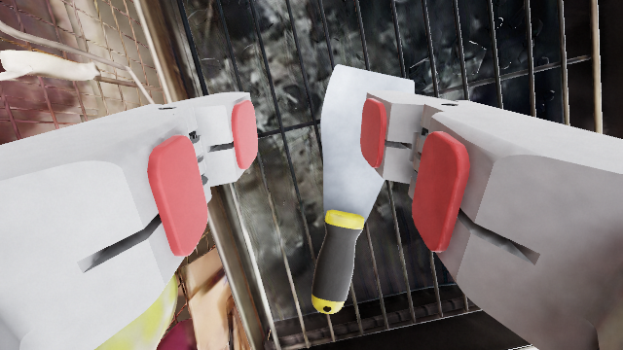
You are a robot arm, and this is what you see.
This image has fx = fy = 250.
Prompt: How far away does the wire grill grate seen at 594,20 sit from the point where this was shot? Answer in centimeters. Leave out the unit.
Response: 19

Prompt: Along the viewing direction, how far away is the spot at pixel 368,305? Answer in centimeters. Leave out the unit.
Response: 28

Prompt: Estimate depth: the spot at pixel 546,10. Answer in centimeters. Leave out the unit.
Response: 22

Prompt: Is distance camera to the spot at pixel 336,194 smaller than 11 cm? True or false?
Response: False.

